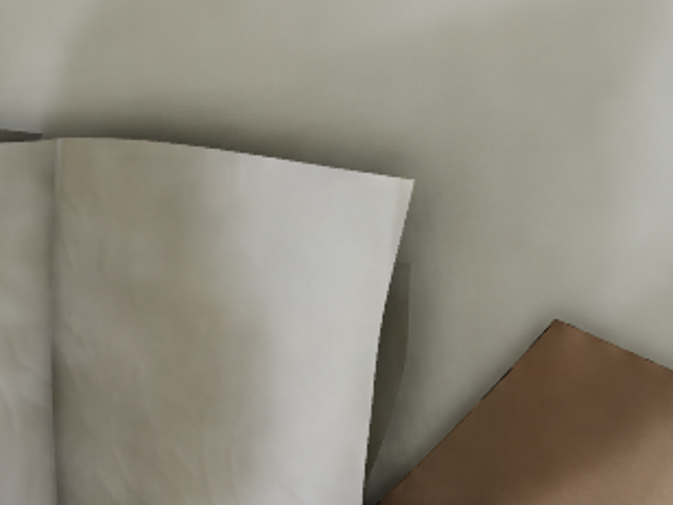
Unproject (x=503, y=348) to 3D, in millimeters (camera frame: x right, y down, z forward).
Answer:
(33, 20, 148)

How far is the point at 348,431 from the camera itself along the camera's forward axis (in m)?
0.126

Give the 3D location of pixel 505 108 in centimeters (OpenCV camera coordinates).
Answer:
(3.2, -2.7, 13.8)

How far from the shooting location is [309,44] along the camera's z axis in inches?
5.36

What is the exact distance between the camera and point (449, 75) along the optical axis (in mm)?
137

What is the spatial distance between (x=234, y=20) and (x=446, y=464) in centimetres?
9.8

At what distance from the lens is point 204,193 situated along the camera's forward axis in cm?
12.6

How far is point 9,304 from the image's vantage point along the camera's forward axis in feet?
0.440

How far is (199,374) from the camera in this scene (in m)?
0.136

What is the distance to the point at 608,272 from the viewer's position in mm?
145

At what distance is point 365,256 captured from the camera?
11.9 cm

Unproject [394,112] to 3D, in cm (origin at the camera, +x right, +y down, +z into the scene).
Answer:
(1.1, -2.6, 13.9)

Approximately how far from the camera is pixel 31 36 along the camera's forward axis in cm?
13.6
